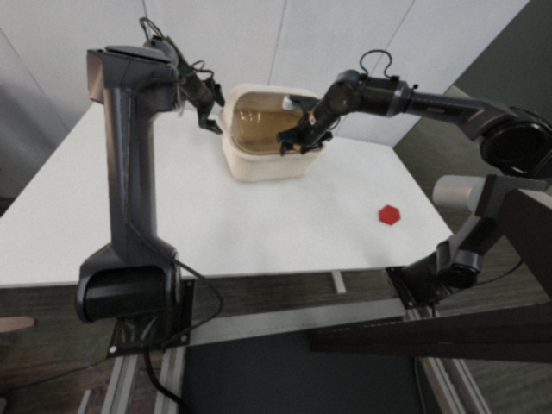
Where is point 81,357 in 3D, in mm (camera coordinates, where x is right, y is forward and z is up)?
(-850, 833, -658)

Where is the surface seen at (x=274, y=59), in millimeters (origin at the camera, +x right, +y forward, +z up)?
(-5, 703, 546)

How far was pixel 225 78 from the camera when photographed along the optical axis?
28.95 inches

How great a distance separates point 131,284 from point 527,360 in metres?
0.34

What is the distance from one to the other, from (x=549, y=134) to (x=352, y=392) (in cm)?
51.2

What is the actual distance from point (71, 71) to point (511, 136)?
3.818 ft

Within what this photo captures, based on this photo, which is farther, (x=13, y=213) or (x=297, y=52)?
(x=297, y=52)

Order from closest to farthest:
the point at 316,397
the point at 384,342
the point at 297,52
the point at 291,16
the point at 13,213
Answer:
the point at 384,342 < the point at 316,397 < the point at 13,213 < the point at 291,16 < the point at 297,52

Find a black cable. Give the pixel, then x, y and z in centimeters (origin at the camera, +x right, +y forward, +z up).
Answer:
[179,400], at (-14.7, 29.1, -29.6)

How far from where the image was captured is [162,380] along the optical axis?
30.2 cm

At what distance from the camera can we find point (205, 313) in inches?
41.06

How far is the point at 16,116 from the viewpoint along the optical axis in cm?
76.3

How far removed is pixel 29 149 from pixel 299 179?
49.21 inches

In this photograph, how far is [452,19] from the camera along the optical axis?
0.66 metres

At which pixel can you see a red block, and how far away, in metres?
[388,213], 0.691 metres

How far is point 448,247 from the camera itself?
0.44 metres

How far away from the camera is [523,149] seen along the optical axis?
0.828ft

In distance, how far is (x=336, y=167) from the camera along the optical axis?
85.5 centimetres

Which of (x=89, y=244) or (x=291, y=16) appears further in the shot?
(x=291, y=16)
